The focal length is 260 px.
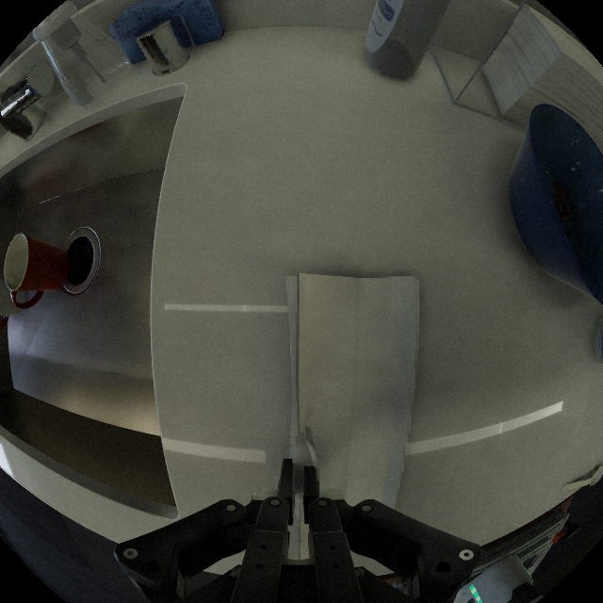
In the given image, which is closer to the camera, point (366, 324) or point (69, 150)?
point (366, 324)

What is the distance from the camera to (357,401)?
15.8 cm

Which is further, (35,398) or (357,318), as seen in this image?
(35,398)

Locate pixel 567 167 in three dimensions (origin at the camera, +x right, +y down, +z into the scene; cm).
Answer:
(27.4, -13.8, 14.4)

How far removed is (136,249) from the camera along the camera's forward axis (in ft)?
1.093

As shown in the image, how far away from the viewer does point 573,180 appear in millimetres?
147

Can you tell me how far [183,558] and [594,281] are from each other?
0.346 meters

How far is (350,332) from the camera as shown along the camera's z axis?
0.155 m

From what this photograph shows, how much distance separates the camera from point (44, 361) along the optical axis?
0.326 m

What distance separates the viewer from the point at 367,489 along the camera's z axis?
15.7 centimetres

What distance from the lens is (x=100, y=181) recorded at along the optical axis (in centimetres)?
32.9

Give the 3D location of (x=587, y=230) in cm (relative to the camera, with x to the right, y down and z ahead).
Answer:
(30.0, -7.5, 15.0)

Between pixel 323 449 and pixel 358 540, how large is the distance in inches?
2.75

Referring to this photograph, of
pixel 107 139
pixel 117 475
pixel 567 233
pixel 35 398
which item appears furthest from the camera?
pixel 35 398

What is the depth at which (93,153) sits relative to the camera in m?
0.248

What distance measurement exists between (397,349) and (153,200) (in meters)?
0.383

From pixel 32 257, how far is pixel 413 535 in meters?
0.495
